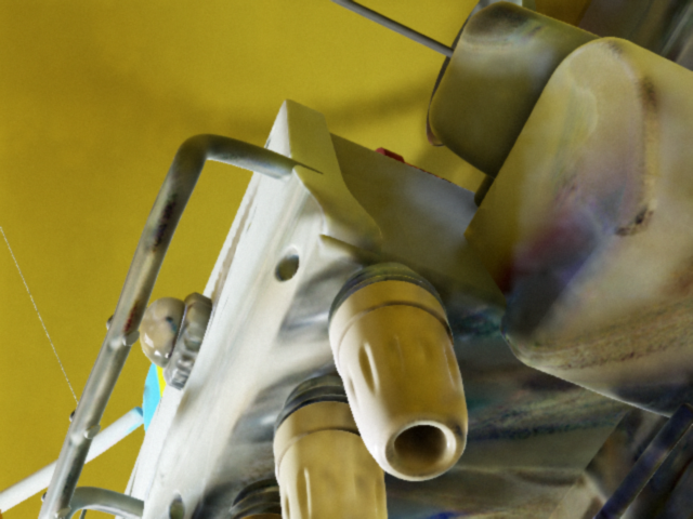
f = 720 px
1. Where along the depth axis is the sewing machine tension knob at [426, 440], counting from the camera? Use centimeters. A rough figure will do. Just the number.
11
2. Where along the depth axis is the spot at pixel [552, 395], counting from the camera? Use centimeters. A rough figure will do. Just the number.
16
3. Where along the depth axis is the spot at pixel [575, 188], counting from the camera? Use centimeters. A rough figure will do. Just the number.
14
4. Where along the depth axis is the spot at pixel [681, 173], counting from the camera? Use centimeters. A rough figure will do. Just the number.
13
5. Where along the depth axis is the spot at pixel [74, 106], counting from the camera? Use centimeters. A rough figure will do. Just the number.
50
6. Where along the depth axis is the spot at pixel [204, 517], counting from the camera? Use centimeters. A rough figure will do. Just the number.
17
